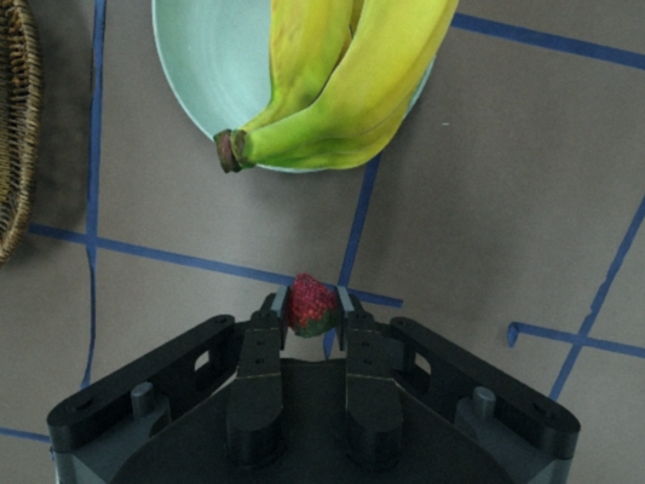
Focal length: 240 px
- Which of the red strawberry at (309, 297) or the surface at (209, 155) is the shorter distance from the camera? Use a full sentence.
- Between the red strawberry at (309, 297) and the surface at (209, 155), the one closer to the camera is the red strawberry at (309, 297).
- For this image, determine the depth of the surface at (599, 136). Roughly is fine. Use a full sentence.
- In this image, the depth of the surface at (599, 136) is roughly 21 centimeters.
- I want to know how far the surface at (121, 355) is from the camera. Roughly is fine. Use a full sentence.
- The surface at (121, 355) sits 24 centimeters from the camera.
- Not the pixel distance, the real one: how far is the surface at (599, 136) from the red strawberry at (309, 297)? Roughly is fine. Use a full sentence.
- From the surface at (599, 136) to the red strawberry at (309, 297) it is 28 centimeters.
